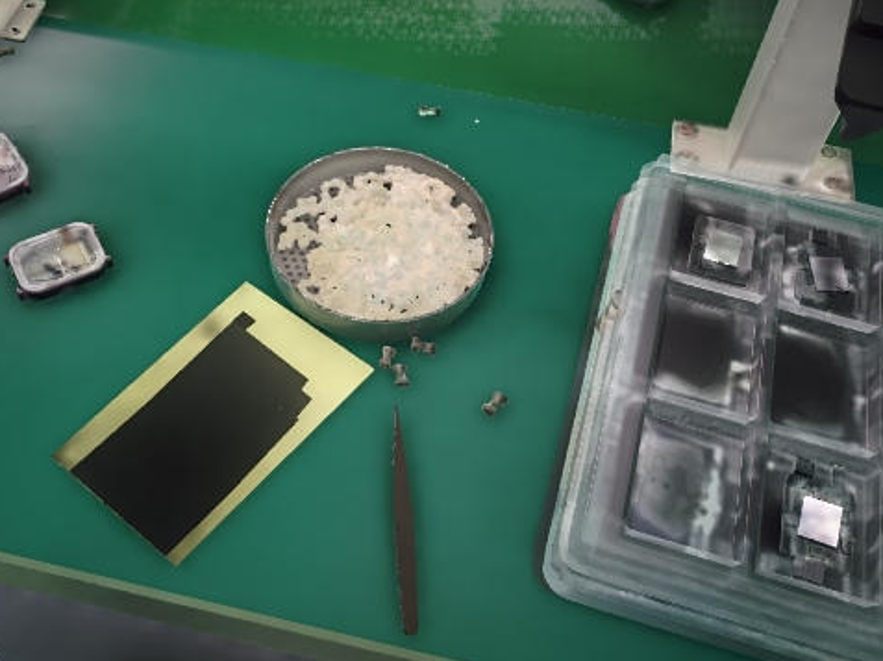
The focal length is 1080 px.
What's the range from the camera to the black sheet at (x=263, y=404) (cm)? Roughly 50.1 cm from the viewpoint.
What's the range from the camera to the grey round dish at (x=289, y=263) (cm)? Roughly 55.5 cm from the viewpoint.
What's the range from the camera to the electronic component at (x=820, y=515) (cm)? Roughly 43.9 cm from the viewpoint.
